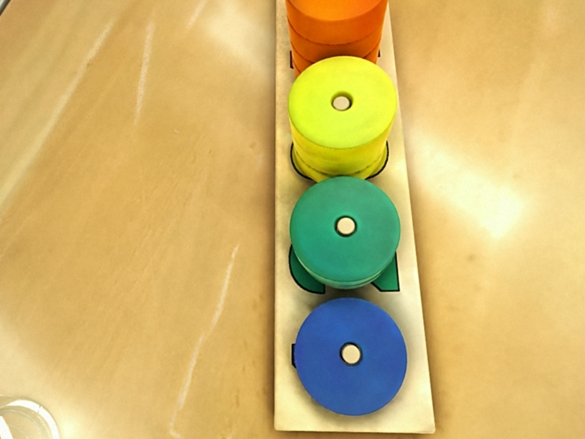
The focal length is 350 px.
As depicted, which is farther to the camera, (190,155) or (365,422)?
(190,155)

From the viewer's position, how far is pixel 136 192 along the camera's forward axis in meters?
0.166

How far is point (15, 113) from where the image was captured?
18.7 centimetres

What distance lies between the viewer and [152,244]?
15.7 cm

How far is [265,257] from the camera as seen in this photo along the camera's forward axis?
0.150m

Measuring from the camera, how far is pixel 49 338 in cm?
14.9

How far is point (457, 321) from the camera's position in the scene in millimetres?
136

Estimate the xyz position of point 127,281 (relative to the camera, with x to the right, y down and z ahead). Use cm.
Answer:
(-7.2, 2.7, 15.3)

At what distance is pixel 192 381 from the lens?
5.45 inches

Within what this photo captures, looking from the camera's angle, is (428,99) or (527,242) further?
(428,99)

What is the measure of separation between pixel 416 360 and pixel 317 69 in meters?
0.107

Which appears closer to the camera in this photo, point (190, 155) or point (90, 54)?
point (190, 155)

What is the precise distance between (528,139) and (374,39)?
0.268 ft

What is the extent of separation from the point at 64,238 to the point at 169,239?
0.166ft

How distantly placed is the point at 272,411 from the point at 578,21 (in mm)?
221

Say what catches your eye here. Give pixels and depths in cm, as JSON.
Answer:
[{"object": "yellow disc", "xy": [309, 89], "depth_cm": 12.3}, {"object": "blue cylinder", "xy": [332, 319], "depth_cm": 11.9}, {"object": "green disc", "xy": [342, 192], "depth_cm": 12.2}]

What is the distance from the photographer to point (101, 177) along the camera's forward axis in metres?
0.170

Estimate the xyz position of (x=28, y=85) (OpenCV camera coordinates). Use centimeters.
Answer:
(-14.2, -7.2, 19.1)
